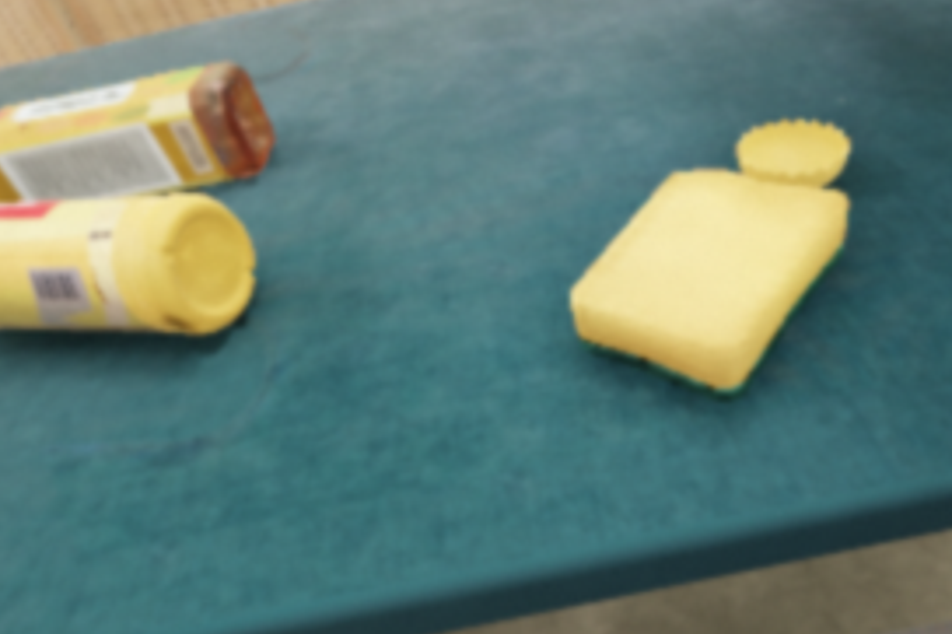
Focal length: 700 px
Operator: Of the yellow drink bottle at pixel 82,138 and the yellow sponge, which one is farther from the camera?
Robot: the yellow drink bottle
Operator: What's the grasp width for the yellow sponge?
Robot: around 7.5 cm
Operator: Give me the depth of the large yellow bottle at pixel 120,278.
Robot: around 28.1 cm
